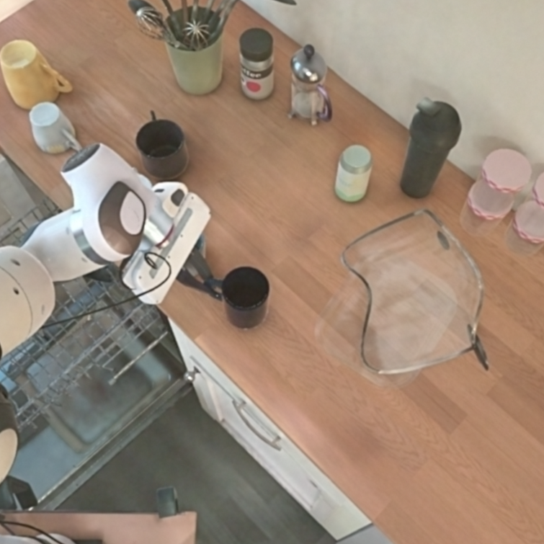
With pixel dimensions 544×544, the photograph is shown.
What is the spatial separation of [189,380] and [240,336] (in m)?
0.309

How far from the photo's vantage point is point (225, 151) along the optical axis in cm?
140.3

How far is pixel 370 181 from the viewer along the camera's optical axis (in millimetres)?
1371

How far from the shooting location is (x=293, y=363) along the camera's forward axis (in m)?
1.203

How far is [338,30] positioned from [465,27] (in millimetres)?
340

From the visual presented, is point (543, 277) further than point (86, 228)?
Yes

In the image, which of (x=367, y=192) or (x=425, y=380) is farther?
(x=367, y=192)

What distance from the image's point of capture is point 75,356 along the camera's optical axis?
6.220 feet

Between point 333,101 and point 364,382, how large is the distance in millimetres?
645

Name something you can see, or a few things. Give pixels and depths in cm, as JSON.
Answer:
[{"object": "clear kitchenware", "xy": [426, 259], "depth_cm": 121.3}, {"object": "black mug", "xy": [157, 141], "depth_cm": 138.8}, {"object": "cylindrical container", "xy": [352, 161], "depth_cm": 124.6}, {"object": "dark container", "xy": [429, 128], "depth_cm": 115.7}, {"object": "whisk", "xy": [174, 42], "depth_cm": 133.1}, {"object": "dishwasher rack", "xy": [19, 366], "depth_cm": 146.9}]

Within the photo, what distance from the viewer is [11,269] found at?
0.706 metres

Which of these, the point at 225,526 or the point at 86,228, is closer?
the point at 86,228

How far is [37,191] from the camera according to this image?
242.7 centimetres

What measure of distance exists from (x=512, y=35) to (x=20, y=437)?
1.514 metres

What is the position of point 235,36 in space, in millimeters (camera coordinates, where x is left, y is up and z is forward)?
(86, 550, 1541)

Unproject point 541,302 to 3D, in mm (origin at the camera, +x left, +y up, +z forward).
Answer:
(-521, -60, 1255)

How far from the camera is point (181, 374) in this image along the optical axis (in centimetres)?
185.7

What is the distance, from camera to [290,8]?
1466 millimetres
